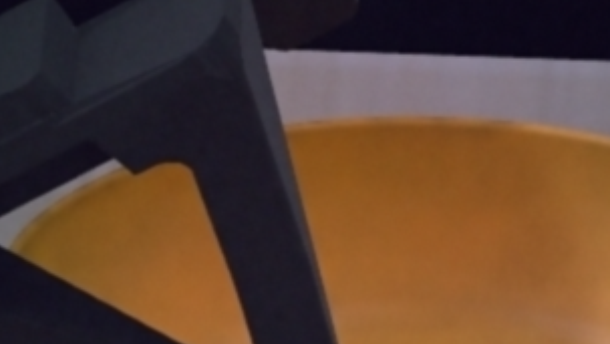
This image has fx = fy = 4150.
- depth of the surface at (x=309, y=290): 20.9 inches.
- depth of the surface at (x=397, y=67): 29.6 inches.
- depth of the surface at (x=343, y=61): 29.6 inches.
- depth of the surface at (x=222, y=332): 25.4 inches.
